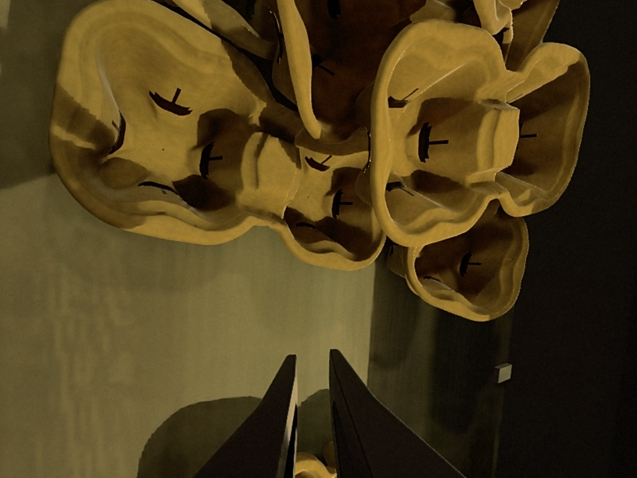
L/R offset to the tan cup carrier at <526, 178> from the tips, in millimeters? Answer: 185 mm to the right
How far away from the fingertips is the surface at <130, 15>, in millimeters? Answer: roughly 175 mm
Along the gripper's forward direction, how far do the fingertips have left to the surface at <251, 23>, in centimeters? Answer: roughly 18.9 cm
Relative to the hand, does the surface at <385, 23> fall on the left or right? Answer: right
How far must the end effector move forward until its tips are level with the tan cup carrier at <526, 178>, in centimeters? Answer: roughly 19.6 cm
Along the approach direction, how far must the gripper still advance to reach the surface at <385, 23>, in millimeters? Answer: roughly 154 mm
